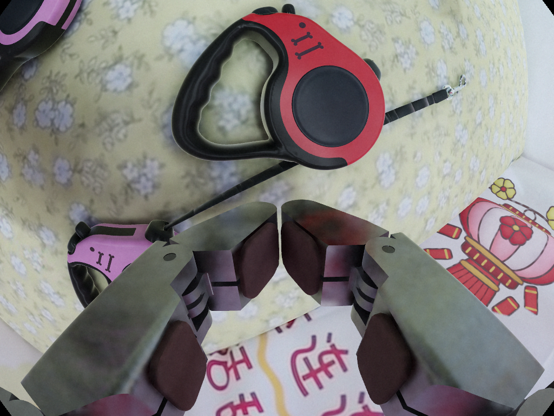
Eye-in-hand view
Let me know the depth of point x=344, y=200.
7.7 inches
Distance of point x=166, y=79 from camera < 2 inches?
No
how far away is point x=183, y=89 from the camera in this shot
4.1 inches
